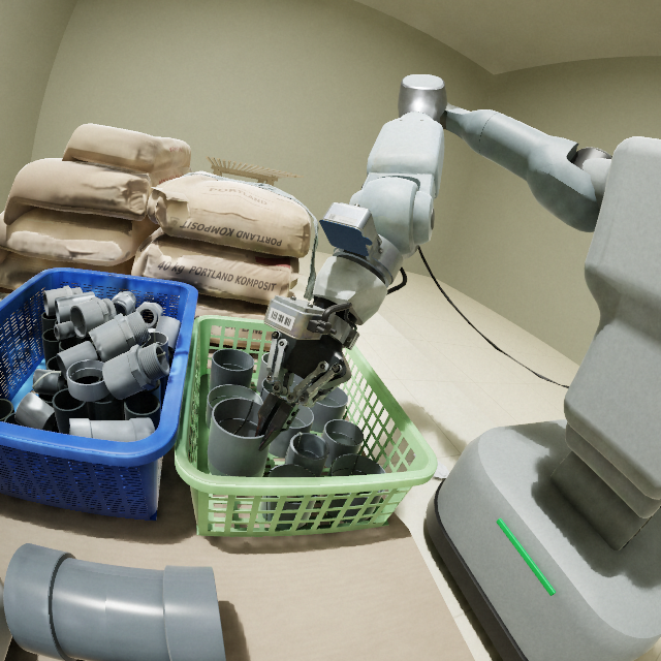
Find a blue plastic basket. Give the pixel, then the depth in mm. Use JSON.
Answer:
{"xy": [86, 484], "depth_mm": 293}

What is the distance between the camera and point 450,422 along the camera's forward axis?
1072 mm

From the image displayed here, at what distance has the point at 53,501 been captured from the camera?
29.3cm

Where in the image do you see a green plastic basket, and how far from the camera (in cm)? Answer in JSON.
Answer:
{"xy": [197, 477], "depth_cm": 29.3}

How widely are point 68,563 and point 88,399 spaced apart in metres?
0.25

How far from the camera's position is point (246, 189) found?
2.388 ft

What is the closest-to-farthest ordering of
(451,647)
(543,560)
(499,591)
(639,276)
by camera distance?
(639,276)
(451,647)
(543,560)
(499,591)

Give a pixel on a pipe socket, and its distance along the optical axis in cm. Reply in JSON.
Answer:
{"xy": [229, 450], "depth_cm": 32.0}

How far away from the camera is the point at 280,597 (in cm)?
31.1

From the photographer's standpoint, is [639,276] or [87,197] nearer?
[639,276]

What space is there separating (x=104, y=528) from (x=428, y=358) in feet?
4.84

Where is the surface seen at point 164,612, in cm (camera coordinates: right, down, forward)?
(-12.3, 21.0, 16.6)

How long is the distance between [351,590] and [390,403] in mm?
296

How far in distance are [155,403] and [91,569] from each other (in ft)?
0.93

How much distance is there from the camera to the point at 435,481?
0.78 m

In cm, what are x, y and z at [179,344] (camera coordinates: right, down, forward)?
(-22.9, 2.1, 47.4)

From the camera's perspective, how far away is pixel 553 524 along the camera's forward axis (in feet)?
1.21

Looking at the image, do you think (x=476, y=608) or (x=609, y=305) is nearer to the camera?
(x=609, y=305)

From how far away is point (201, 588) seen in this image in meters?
0.20

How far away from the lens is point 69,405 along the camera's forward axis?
0.39 metres
